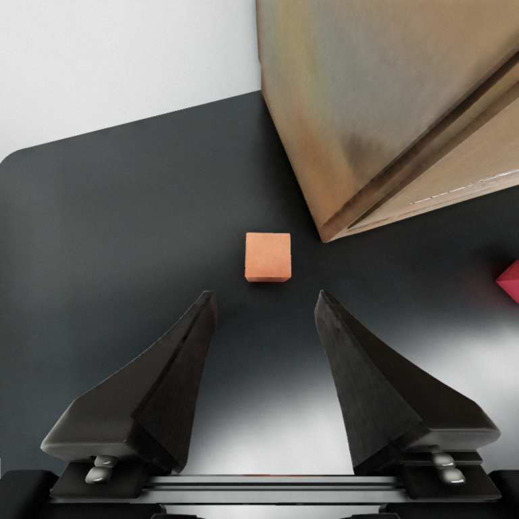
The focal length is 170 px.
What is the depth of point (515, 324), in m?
0.15
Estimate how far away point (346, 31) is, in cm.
7.6
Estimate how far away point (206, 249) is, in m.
0.17
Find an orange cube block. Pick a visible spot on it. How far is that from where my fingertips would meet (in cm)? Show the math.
Where the fingertips would meet: at (266, 301), depth: about 11.3 cm
Orange cube block: at (267, 267), depth: about 12.9 cm
Ahead = object depth - fingertip depth = 12.9 - 11.3 = 1.6 cm
Right of the fingertips: about 0.2 cm
Down from the fingertips: about -2.0 cm
Total distance = sqrt(ahead^2 + right^2 + down^2) = sqrt(1.6^2 + 0.2^2 + (-2.0)^2) = 2.6 cm
